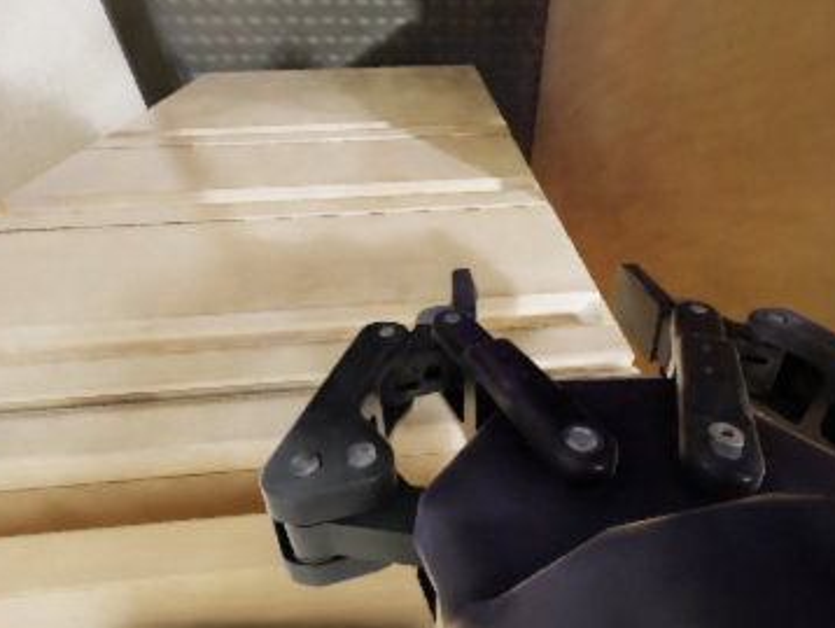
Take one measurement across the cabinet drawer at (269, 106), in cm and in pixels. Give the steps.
Real size ≈ 38.2 cm
Edge pixels: (145, 111), (491, 98)
Size in the image = sqrt((491 - 145)^2 + (111 - 98)^2) = 346 px
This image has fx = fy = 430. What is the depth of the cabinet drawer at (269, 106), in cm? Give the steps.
Distance = focal length * real size / size in the image = 430 * 38.2 / 346 = 47.5 cm
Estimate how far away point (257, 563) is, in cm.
13.9
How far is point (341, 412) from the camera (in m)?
0.09
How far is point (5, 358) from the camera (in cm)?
19.7
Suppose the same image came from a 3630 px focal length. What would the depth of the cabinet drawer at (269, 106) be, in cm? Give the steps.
Distance = focal length * real size / size in the image = 3630 * 38.2 / 346 = 400.8 cm
